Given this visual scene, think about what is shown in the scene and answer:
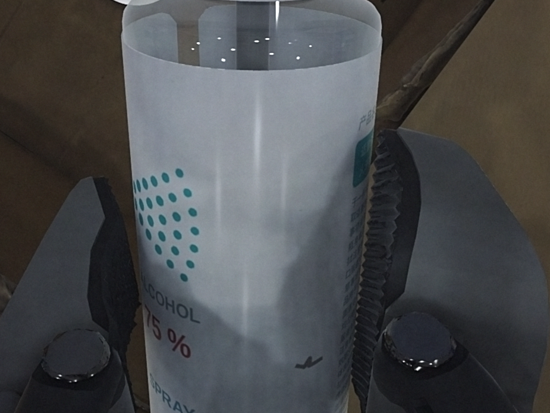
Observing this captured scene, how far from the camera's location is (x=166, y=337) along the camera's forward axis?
0.392 ft

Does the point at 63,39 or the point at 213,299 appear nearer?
the point at 213,299

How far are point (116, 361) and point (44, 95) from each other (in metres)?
0.336

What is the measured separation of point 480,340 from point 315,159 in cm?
3.3

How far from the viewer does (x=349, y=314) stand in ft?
0.405

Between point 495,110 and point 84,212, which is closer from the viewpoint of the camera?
point 84,212

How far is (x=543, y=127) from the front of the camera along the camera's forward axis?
8.63 inches

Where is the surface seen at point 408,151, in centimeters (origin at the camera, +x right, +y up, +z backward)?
(1.8, 0.7, -9.6)

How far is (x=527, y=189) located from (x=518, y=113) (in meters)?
0.024

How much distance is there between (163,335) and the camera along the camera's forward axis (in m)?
0.120

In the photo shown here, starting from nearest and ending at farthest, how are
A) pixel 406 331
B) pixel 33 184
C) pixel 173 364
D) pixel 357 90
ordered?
pixel 406 331, pixel 357 90, pixel 173 364, pixel 33 184

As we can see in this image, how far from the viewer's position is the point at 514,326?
8.5 cm

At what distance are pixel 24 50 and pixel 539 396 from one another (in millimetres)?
312

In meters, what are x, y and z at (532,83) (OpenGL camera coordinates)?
(0.080, 0.038, -0.220)

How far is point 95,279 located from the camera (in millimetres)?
104

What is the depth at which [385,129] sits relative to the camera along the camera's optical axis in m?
0.102

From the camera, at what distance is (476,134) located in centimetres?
22.6

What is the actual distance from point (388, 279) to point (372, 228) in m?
0.023

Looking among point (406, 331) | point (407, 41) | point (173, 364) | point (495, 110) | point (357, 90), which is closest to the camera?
point (406, 331)

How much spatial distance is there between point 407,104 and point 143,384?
14.8 centimetres

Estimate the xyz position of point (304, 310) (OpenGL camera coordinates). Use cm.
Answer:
(0.5, -1.7, -11.3)

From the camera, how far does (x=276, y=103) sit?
95 mm

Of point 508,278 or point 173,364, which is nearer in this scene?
point 508,278
